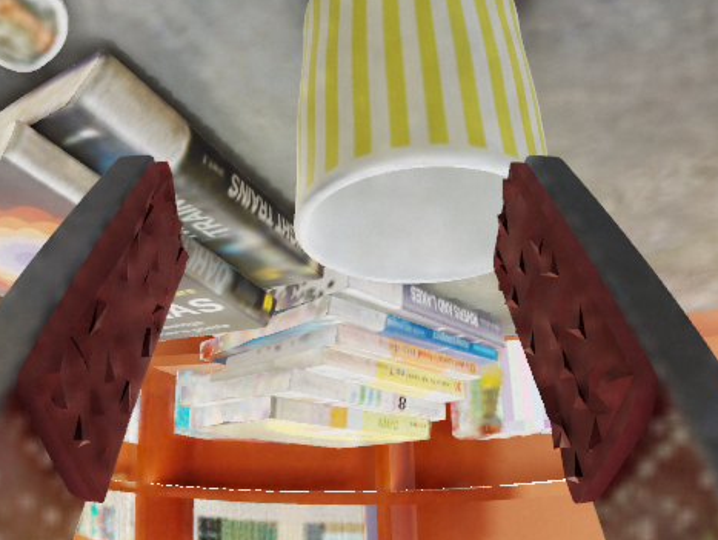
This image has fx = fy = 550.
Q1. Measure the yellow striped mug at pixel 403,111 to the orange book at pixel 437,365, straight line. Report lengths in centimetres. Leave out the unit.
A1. 39.4

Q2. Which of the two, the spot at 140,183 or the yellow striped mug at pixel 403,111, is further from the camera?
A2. yellow striped mug at pixel 403,111

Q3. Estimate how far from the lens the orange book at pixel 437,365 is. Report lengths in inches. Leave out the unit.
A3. 19.7

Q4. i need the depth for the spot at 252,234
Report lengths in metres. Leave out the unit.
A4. 0.303

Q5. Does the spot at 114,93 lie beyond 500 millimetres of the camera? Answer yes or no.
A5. No

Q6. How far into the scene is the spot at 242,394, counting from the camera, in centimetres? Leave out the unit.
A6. 44.6

